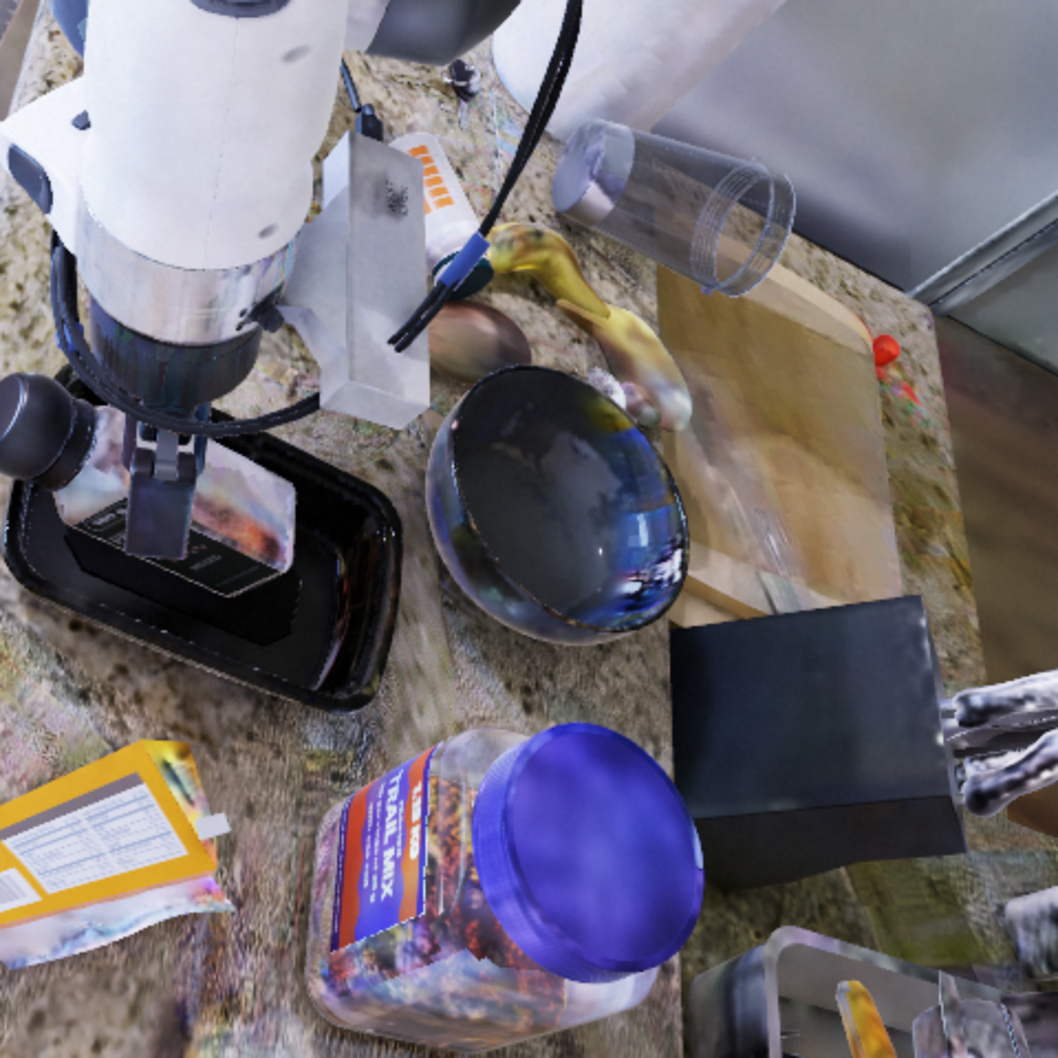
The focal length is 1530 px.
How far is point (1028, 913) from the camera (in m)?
1.225
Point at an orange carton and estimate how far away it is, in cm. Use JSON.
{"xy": [14, 871], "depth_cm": 67.8}
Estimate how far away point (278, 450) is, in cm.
85.4
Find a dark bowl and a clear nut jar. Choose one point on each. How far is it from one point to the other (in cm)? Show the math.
Dark bowl: pixel (571, 501), depth ≈ 100.5 cm
Clear nut jar: pixel (413, 981), depth ≈ 69.4 cm
Difference across the image ≈ 25.2 cm
Depth difference = 100.5 − 69.4 = 31.1 cm
Distance = √(difference across the image² + depth difference²) = √(25.2² + 31.1²) = 40.0 cm
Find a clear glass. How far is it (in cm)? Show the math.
Pixel: (616, 197)
Opposite edges: (571, 135), (781, 253)
Size in pixels = √((781 − 571)² + (253 − 135)²) = 241 px
Physical size ≈ 17.9 cm
Distance = focal length × physical size ÷ size in pixels = 1530 × 17.9 ÷ 241 = 113.6 cm
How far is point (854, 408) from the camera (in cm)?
138.7
